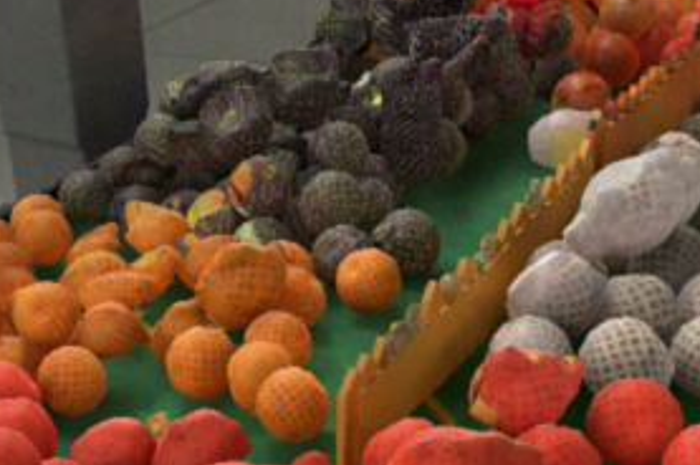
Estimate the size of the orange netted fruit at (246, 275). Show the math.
True span ≈ 9.3 cm
Edges: (209, 313), (275, 247)
Span in pixels = √((275 - 209)² + (313 - 247)²) = 93 px
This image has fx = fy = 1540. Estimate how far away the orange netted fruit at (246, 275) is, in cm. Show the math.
Distance = focal length × true span / span in pixels = 1540 × 9.3 / 93 = 154.0 cm
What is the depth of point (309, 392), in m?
1.401
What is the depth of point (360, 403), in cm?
134.3
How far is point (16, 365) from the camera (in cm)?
155.3
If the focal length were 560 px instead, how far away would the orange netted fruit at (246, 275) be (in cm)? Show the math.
Distance = focal length × true span / span in pixels = 560 × 9.3 / 93 = 56.0 cm
